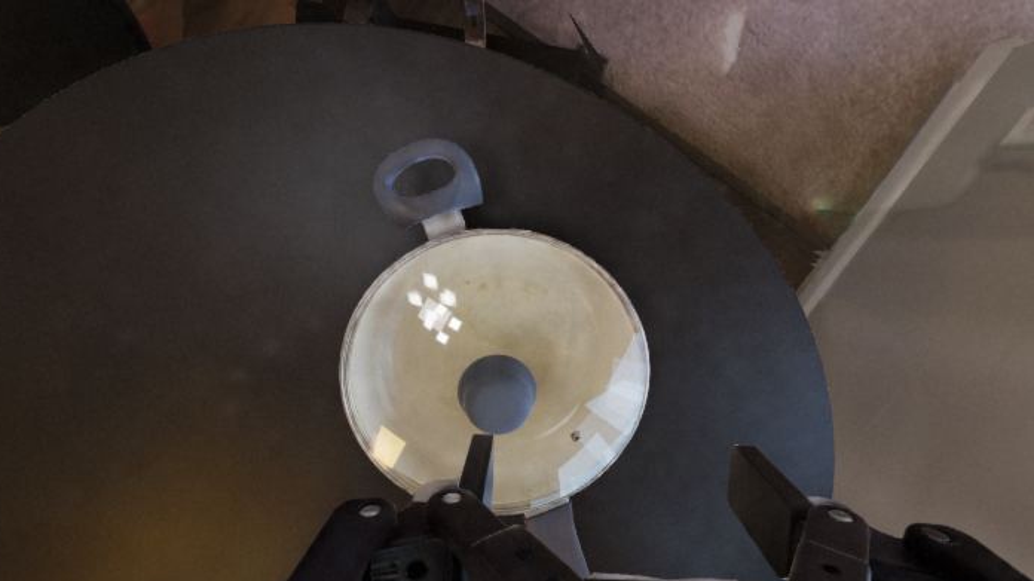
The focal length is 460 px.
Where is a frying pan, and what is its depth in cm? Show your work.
Pixel: (449, 204)
Endpoints: (380, 205), (476, 173)
Span in the image = √((476 - 380)² + (205 - 173)²) = 101 px
True span ≈ 7.9 cm
Distance from the camera = focal length × true span / span in the image = 460 × 7.9 / 101 = 36.0 cm
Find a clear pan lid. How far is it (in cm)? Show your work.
Pixel: (548, 317)
Endpoints: (346, 331), (644, 405)
Span in the image = √((644 - 346)² + (405 - 331)²) = 307 px
True span ≈ 26.4 cm
Distance from the camera = focal length × true span / span in the image = 460 × 26.4 / 307 = 39.6 cm
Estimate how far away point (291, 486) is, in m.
0.499
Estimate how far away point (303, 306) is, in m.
0.449
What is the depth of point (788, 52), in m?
1.111
